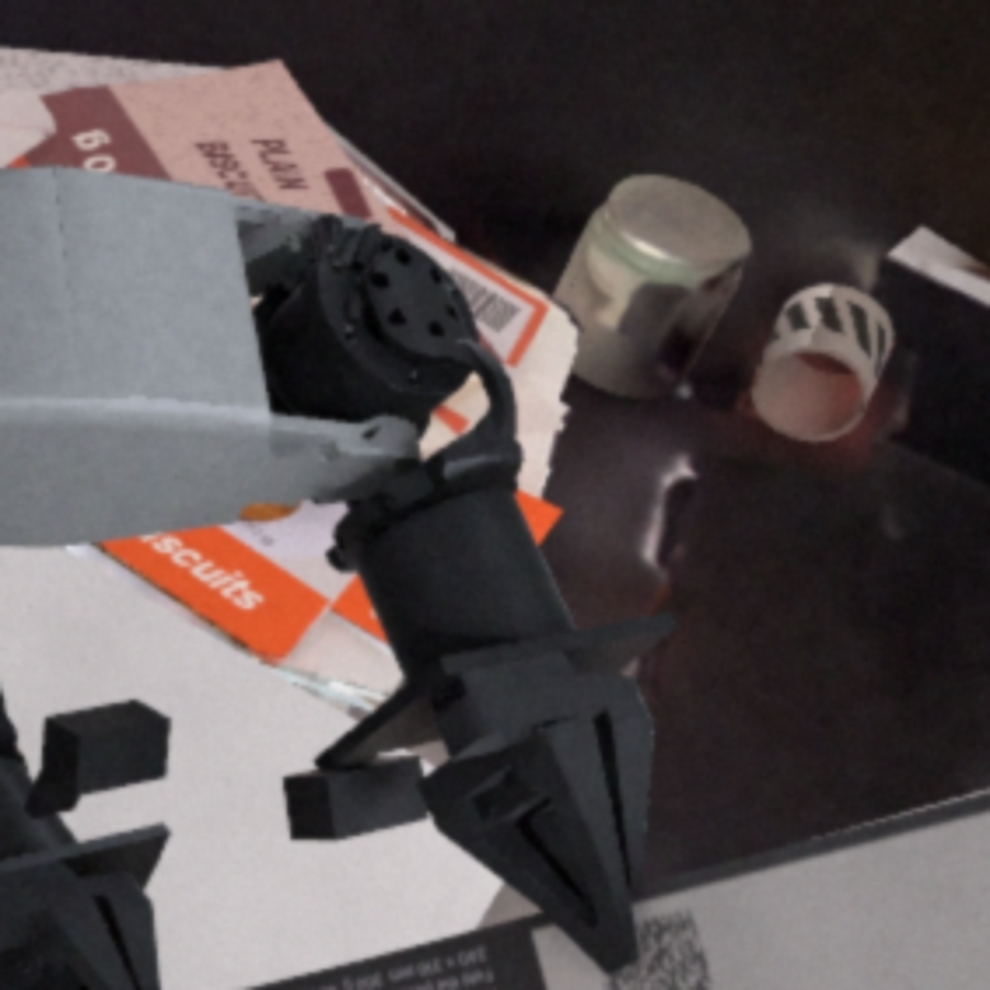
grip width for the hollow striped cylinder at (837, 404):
0.3 ft
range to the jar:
7.1 ft
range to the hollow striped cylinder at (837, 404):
7.5 ft
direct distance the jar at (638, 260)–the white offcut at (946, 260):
1.4 ft
